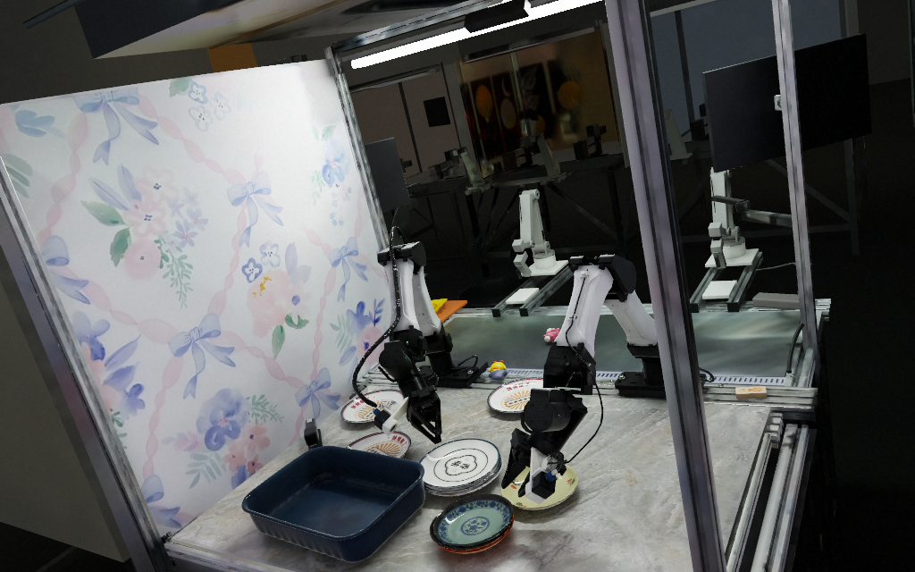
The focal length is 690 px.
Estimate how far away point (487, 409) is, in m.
1.720
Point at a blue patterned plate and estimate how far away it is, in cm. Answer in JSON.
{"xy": [469, 525], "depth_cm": 126.1}
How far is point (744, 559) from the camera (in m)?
1.190
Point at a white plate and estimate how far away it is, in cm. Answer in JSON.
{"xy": [467, 461], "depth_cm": 146.6}
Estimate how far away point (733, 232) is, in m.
2.150
